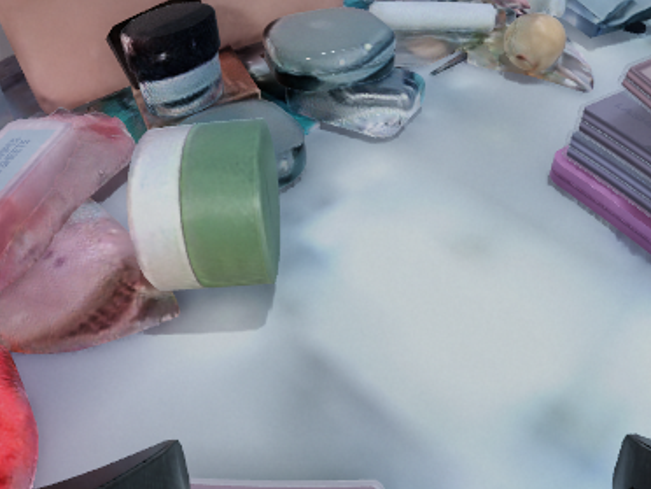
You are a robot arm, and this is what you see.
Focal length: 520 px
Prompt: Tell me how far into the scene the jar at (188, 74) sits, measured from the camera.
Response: about 27.2 centimetres

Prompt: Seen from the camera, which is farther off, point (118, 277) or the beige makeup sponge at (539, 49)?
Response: the beige makeup sponge at (539, 49)

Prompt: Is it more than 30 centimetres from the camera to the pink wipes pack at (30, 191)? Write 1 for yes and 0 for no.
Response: 0

